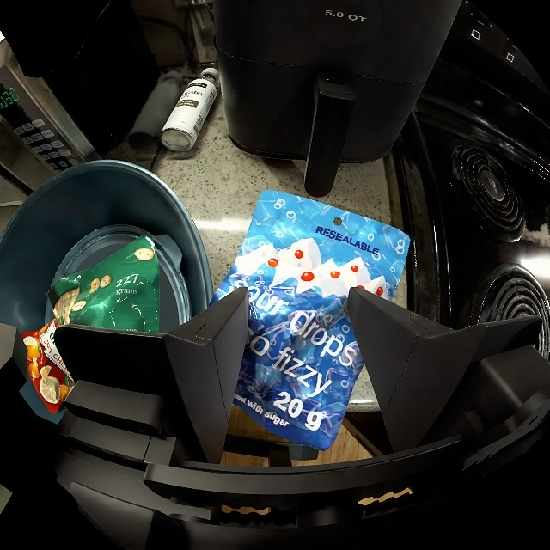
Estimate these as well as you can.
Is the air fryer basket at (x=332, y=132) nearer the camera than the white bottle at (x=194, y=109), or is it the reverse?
It looks like the air fryer basket is nearer.
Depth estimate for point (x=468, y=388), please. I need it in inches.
About 1.7 inches.
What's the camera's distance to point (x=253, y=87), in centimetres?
Looks like 21.8 centimetres.
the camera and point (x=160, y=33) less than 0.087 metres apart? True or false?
False
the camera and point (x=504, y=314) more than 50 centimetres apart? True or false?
False
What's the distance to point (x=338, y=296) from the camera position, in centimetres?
11.2 centimetres, roughly.
